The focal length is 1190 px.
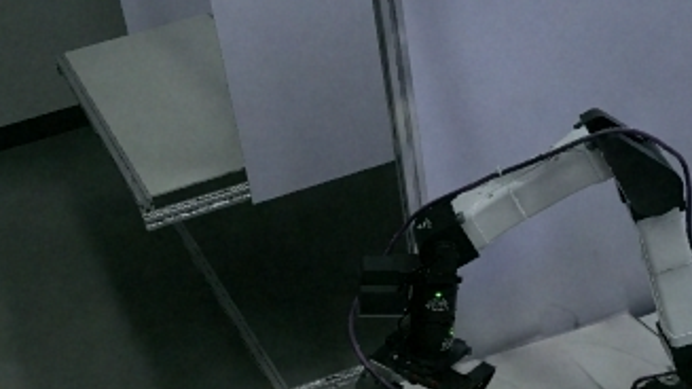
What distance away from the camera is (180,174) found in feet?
8.480

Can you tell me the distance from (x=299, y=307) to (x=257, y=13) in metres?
1.280

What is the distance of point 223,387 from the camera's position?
3168mm

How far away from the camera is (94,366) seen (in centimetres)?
335.8

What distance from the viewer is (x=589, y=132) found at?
1430mm

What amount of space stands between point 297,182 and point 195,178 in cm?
22.0

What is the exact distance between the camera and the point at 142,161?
268.1 cm

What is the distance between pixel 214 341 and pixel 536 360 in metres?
1.752

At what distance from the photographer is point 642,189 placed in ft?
4.576

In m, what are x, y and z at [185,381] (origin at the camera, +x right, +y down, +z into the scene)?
(-0.442, 0.514, 3.222)

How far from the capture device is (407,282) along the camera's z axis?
1.458 m

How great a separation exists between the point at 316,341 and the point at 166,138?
828mm

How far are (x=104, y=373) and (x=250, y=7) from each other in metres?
1.366

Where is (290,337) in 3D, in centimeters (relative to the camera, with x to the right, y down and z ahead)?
(-15.6, 40.4, 334.6)

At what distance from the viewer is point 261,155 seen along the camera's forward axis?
252.7cm

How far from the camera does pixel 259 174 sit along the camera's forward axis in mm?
2542

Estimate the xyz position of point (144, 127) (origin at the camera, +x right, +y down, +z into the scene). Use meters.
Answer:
(-0.486, -0.161, 2.864)
